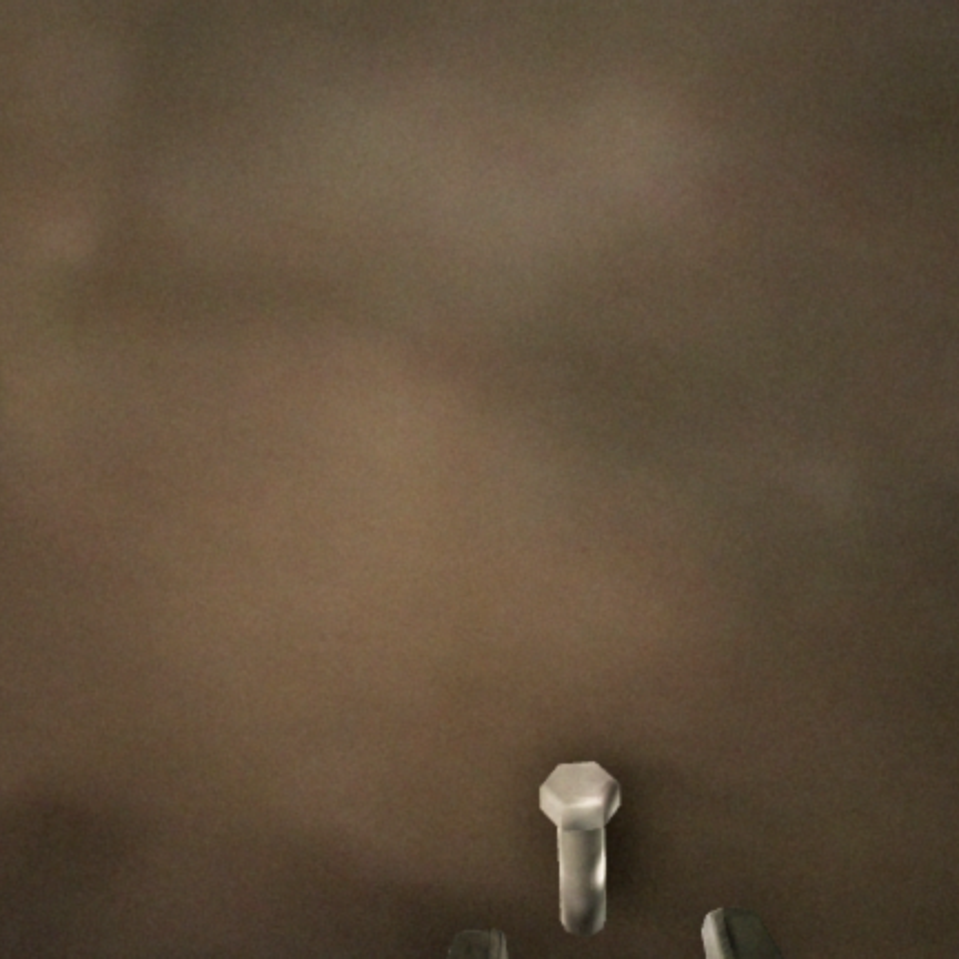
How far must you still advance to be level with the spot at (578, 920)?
I'd say 0.3 inches.
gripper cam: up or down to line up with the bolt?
The answer is up.
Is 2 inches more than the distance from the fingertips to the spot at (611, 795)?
yes
